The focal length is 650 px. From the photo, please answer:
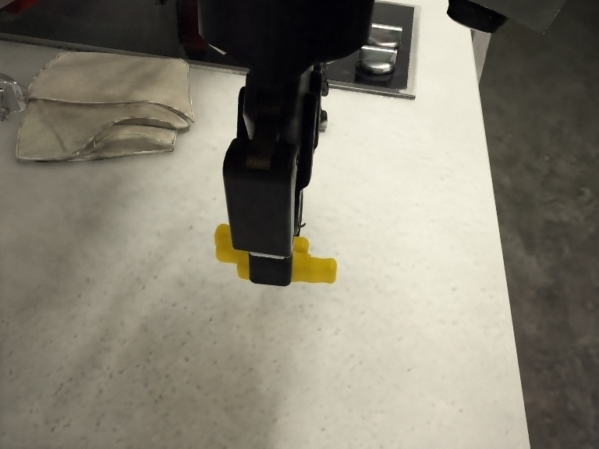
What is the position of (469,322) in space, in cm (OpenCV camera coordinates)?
(10.9, 6.2, 41.6)

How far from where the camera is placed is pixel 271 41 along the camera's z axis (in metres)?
0.250

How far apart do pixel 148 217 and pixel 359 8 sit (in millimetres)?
270

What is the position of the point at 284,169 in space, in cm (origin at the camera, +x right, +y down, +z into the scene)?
(-0.6, -2.1, 24.8)

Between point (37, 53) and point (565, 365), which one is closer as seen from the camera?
point (37, 53)

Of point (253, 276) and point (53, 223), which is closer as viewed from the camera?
point (253, 276)

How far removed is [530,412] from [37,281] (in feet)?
4.335

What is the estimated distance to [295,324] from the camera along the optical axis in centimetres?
40.1

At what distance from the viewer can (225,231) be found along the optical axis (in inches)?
14.18

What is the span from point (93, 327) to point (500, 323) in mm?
253

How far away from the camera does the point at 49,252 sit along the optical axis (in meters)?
0.436

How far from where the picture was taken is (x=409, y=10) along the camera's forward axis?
893 millimetres

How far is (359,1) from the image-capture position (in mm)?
254

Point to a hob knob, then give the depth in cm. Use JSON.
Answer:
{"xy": [367, 55], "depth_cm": 71.2}

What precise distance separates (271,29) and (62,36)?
55.1cm

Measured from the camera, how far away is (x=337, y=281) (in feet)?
1.435

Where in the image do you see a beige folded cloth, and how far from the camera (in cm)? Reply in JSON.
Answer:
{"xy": [118, 91], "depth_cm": 59.4}

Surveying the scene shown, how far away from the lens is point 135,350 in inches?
14.73

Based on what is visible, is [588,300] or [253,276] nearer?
[253,276]
